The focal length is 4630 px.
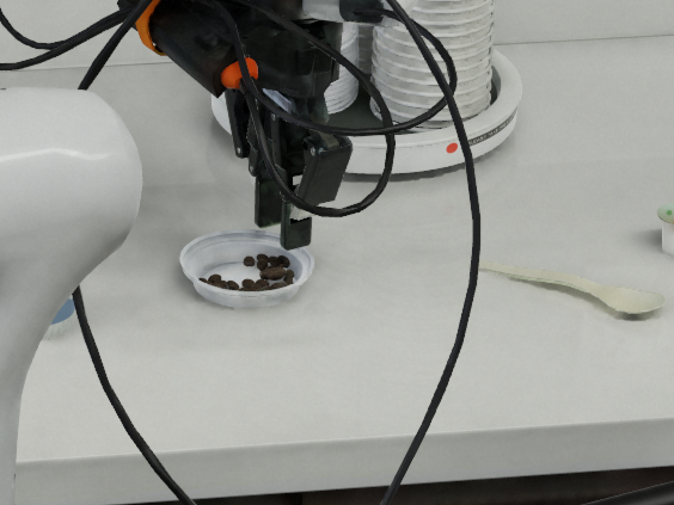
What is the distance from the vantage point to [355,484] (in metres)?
3.035

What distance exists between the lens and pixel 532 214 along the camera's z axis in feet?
10.899

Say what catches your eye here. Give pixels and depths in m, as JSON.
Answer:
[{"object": "pale yellow spoon", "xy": [643, 301], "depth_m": 3.201}]

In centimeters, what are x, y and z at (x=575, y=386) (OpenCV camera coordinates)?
(15.9, 8.9, 309.4)

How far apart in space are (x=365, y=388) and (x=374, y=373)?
0.023 m

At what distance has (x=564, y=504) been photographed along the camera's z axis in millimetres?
3101

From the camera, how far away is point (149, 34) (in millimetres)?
3098

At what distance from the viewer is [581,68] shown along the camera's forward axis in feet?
11.645

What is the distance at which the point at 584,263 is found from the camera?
325.6 centimetres

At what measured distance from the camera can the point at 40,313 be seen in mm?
2572

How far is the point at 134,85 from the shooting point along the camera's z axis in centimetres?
349.1

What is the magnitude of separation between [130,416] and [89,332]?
31.3cm

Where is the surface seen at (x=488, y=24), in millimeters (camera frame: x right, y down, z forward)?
(110, -165, 3363)

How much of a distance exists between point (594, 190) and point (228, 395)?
1.373 ft
